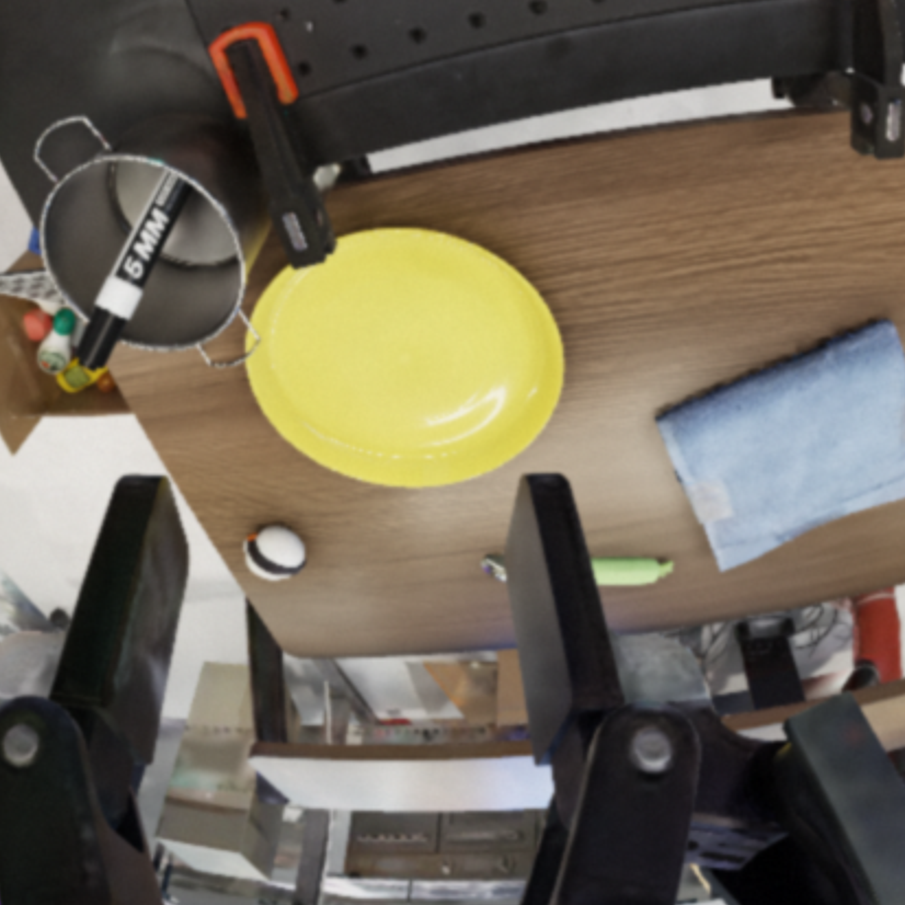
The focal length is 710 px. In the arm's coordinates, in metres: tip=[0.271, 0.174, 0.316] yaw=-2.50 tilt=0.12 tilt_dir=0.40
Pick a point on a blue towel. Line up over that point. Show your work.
Blue towel: at (833, 430)
Spot straight below the gripper: (421, 90)
Gap right in the image ≈ 0.275 m
Gap up in the image ≈ -0.183 m
Image right, in the arm's axes = (cos(yaw), sin(yaw)) = (cos(-2.50), sin(-2.50)) = (-0.801, -0.598)
Image up, in the arm's axes = (-sin(yaw), cos(yaw)) = (0.598, -0.801)
Move = gap right · image right + gap up · image up = 0.275 · (-0.801, -0.598) + (-0.183) · (0.598, -0.801) = (-0.330, -0.018) m
Target = tip + move = (0.271, 0.174) + (-0.330, -0.018) = (-0.059, 0.156) m
Distance to move = √((-0.330)² + (-0.018)²) = 0.330 m
Lined up to begin with (within 0.02 m)? 0.330 ≥ 0.02, so no
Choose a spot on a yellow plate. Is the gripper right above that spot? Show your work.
Yellow plate: at (480, 364)
Spot straight below the gripper: (421, 90)
Gap right in the image ≈ 0.040 m
Gap up in the image ≈ -0.167 m
Image right, in the arm's axes = (cos(yaw), sin(yaw)) = (cos(-2.50), sin(-2.50)) = (-0.801, -0.598)
Image up, in the arm's axes = (-sin(yaw), cos(yaw)) = (0.598, -0.801)
Move = gap right · image right + gap up · image up = 0.040 · (-0.801, -0.598) + (-0.167) · (0.598, -0.801) = (-0.132, 0.110) m
Target = tip + move = (0.271, 0.174) + (-0.132, 0.110) = (0.139, 0.284) m
Distance to move = √((-0.132)² + 0.110²) = 0.172 m
Lined up (within 0.02 m)? 0.172 ≥ 0.02, so no
